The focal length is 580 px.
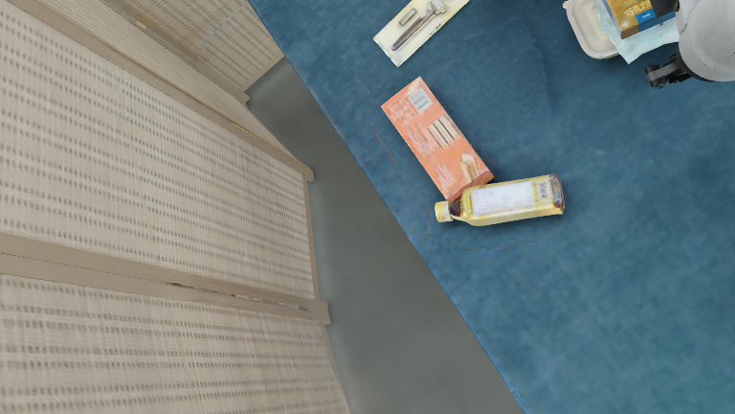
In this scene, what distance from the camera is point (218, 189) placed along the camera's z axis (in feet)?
4.928

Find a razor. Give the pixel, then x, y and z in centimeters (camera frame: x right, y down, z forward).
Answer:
[412, 33], at (8.7, -33.8, 113.5)

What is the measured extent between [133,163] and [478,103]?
72.7cm

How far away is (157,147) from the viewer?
132.0cm

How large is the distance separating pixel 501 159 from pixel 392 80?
278mm

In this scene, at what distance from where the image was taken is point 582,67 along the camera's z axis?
3.269 feet

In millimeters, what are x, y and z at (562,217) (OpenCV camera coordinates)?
(317, 16, 947)

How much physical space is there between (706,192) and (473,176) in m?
0.347

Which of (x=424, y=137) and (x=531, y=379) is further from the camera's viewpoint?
(x=424, y=137)

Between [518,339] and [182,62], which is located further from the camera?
[182,62]

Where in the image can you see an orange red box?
(429,133)

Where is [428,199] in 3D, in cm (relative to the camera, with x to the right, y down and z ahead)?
(10.9, -1.3, 104.8)

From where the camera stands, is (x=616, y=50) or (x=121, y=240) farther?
(x=121, y=240)

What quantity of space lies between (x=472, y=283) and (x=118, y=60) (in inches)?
35.11

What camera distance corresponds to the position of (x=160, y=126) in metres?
1.348

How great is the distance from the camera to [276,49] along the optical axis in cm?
213.7

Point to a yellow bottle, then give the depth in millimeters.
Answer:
[509,194], 929 millimeters

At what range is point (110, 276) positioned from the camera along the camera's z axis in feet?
3.584

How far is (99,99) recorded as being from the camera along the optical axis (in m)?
1.188

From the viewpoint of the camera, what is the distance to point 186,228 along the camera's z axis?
1341 mm
